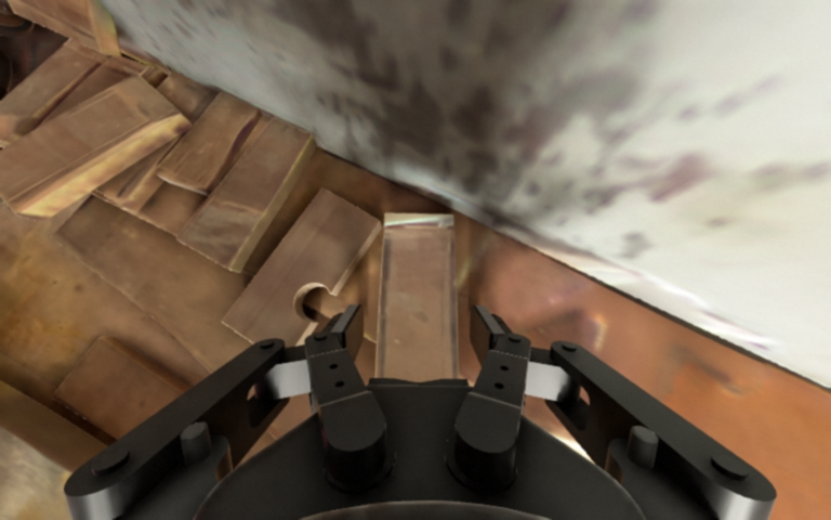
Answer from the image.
Check: the surface at (332, 120) lies to the left of the end effector? (yes/no)
yes
State whether the surface at (117, 398) appears left or right of the gripper.
Confirmed: left.
In the gripper's frame of reference, is the surface at (332, 120) up or down from the jaws' axis, and how much?
Looks like 0.112 meters up.
